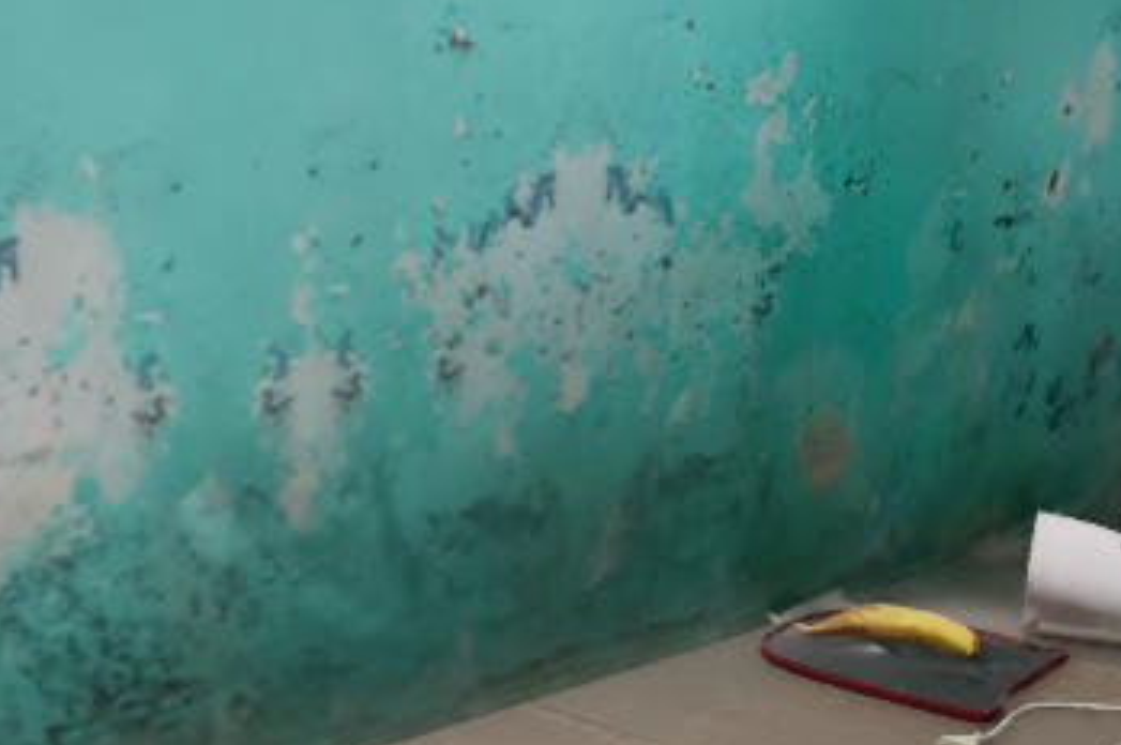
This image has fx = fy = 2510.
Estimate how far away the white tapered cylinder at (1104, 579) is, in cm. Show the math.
Physical span ≈ 10.4 cm
Opposite edges: (1095, 638), (1113, 530)
Span in the image = √((1113 - 1095)² + (638 - 530)²) = 109 px
Distance from the camera = focal length × physical span / span in the image = 2510 × 10.4 / 109 = 239.5 cm
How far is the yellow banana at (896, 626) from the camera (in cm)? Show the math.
Physical span ≈ 13.9 cm
Opposite edges: (829, 618), (975, 636)
Span in the image = √((975 - 829)² + (636 - 618)²) = 147 px
Distance from the camera = focal length × physical span / span in the image = 2510 × 13.9 / 147 = 237.3 cm
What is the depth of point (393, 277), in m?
2.003
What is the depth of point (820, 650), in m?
2.340
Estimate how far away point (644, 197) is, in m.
2.186
